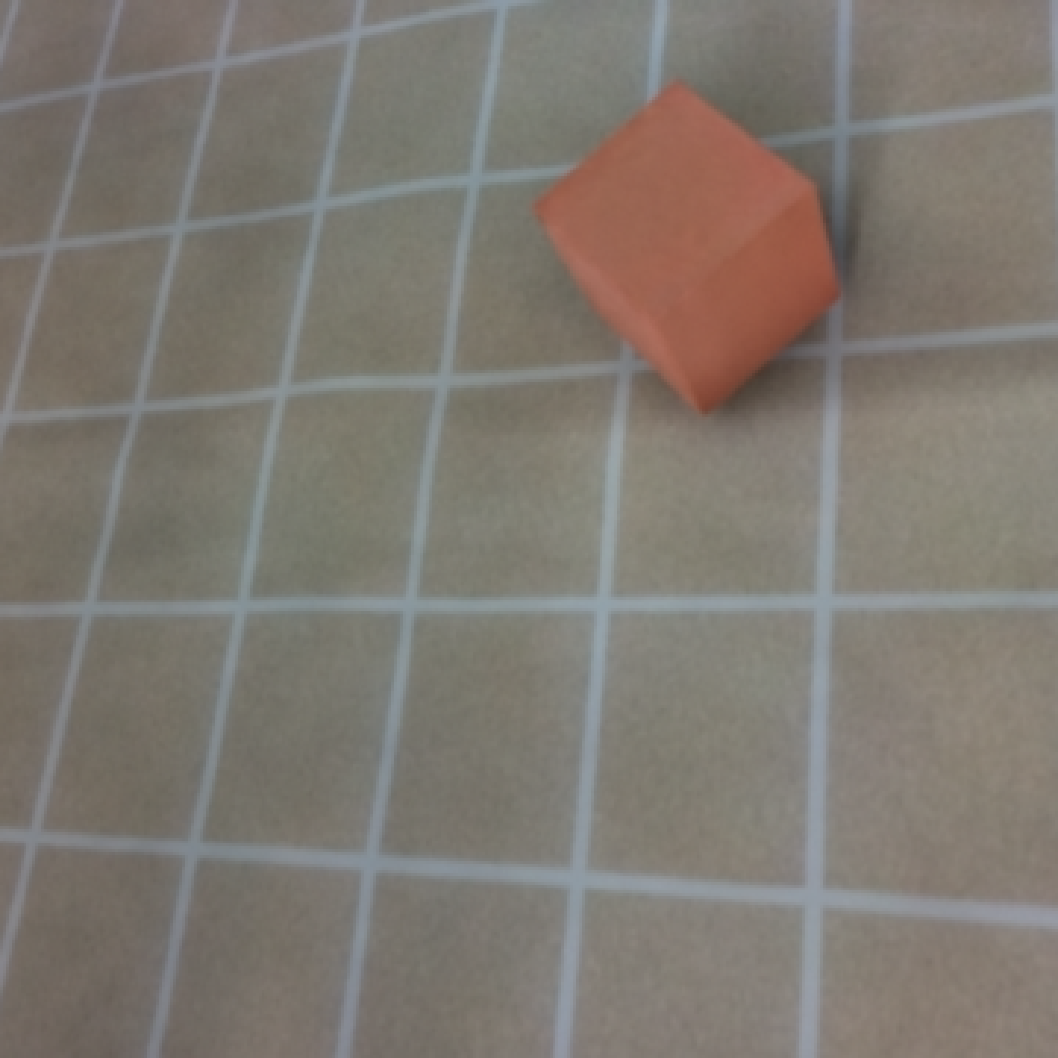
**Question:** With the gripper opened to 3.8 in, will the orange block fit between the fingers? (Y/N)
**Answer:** Y

